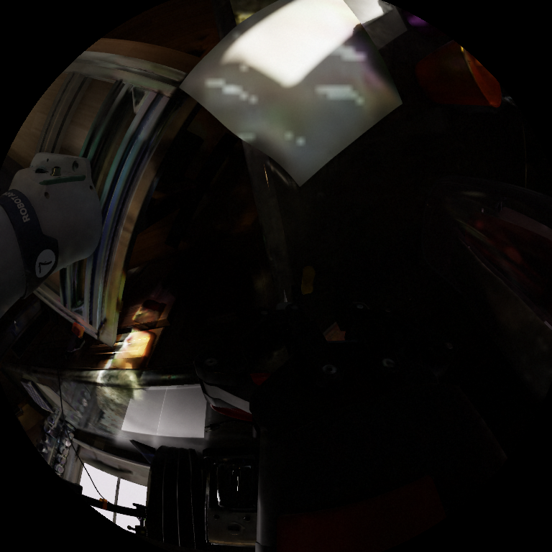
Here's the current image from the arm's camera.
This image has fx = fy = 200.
Question: How far does the small yellow cylinder at (310, 272) lie from the point of view of this shot?
Answer: 19.7 cm

Question: Is pixel (437, 388) further away from the camera than pixel (328, 57)?
Answer: nope

Question: How far off is pixel (208, 446) from whoever took this picture?
Answer: 45.0 cm

Question: In three-dimensional space, how far apart are the small yellow cylinder at (310, 272) and pixel (113, 412)?
Answer: 60.5 cm

